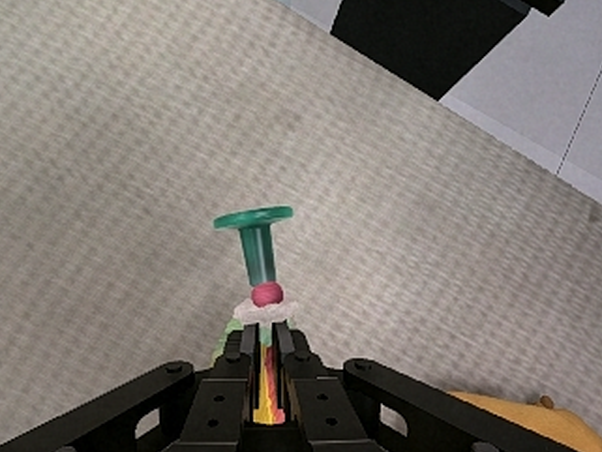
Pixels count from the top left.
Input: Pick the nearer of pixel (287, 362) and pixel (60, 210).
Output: pixel (287, 362)
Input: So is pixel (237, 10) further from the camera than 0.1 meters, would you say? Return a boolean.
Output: True
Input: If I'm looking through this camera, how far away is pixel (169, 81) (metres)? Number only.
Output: 0.238
